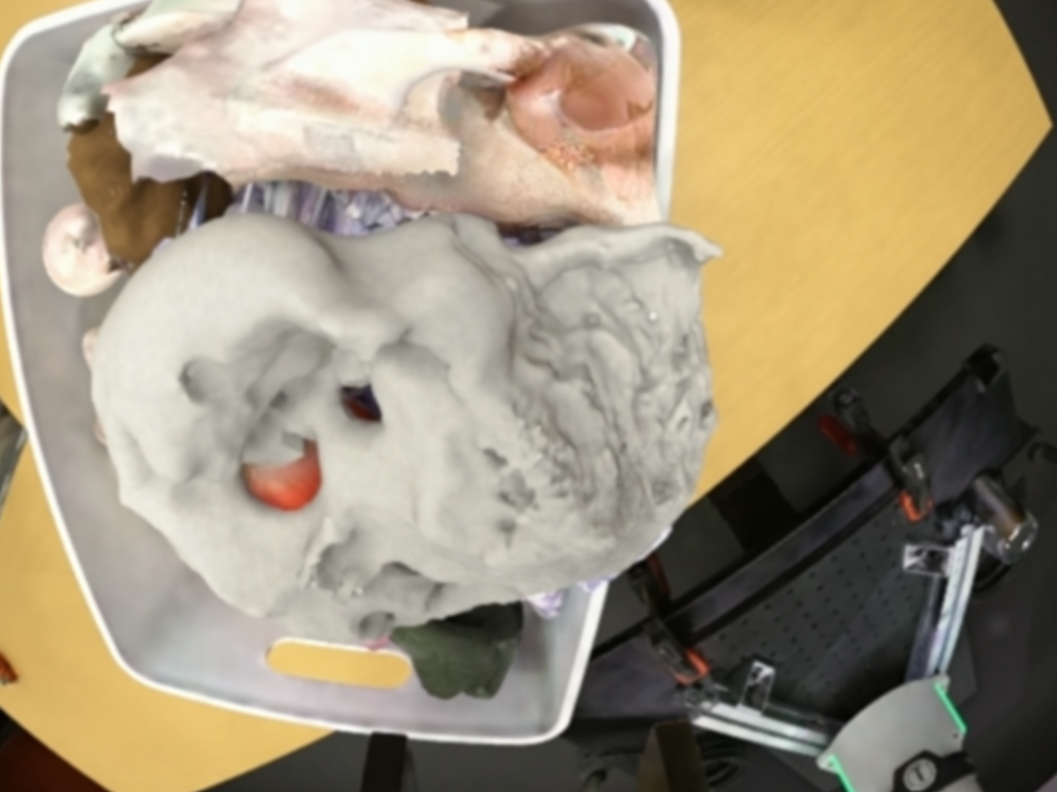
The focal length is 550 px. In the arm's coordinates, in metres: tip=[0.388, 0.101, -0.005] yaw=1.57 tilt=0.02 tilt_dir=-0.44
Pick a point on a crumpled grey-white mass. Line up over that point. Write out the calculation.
Crumpled grey-white mass: at (581, 397)
Going straight down, the gripper lands at: (520, 569)
Offset right in the picture: about 0.018 m
Offset up in the picture: about 0.044 m
Picture right, in the arm's axes = (cos(yaw), sin(yaw)) = (cos(1.57), sin(1.57)) = (0.001, 1.000)
Picture up, in the arm's axes = (-sin(yaw), cos(yaw)) = (-1.000, 0.001)
Move = offset right * picture right + offset up * picture up = 0.018 * (0.001, 1.000) + 0.044 * (-1.000, 0.001) = (-0.044, 0.018) m
New position = tip + move = (0.388, 0.101) + (-0.044, 0.018) = (0.344, 0.119) m
Distance to move = sqrt((-0.044)^2 + 0.018^2) = 0.048 m
Lined up to begin with (within 0.02 m)? 0.048 >= 0.02, so no
